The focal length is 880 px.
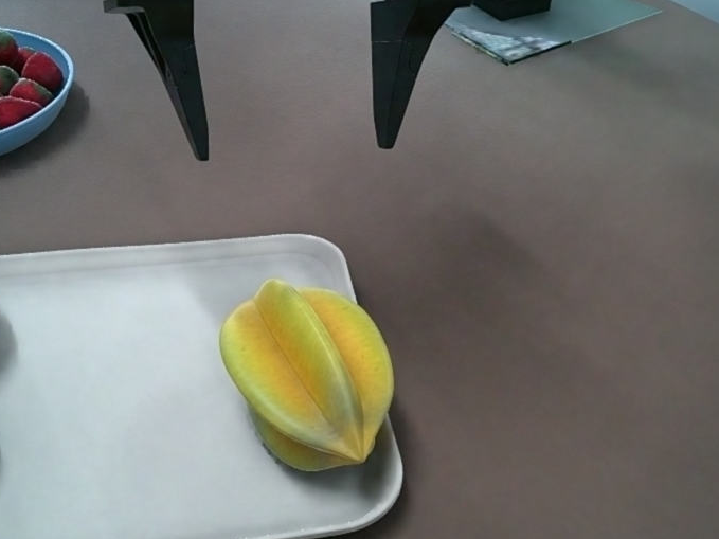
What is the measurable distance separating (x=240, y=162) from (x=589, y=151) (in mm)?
264

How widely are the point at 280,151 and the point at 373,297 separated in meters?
0.177

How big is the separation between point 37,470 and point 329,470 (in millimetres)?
139

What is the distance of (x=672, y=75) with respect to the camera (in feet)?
2.556

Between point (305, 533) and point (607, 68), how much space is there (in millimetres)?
556

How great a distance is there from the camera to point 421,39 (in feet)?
1.338

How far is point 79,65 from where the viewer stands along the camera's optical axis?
2.487 ft

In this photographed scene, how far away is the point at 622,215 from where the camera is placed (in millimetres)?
609

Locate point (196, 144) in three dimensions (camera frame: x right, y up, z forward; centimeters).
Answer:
(-7.1, 5.5, 38.7)

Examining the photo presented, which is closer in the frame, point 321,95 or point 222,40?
point 321,95

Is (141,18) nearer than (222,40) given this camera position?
Yes

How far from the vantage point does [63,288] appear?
52.3cm

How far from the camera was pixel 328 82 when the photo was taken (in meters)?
0.749

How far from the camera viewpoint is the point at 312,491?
415 mm

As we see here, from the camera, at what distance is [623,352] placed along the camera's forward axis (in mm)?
502

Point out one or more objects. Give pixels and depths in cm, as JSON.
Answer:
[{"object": "yellow star fruit", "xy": [311, 370], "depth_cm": 39.6}, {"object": "strawberry", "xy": [0, 47], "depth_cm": 66.5}]

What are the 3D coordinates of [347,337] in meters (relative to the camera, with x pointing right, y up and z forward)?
(-0.006, -0.033, 0.424)
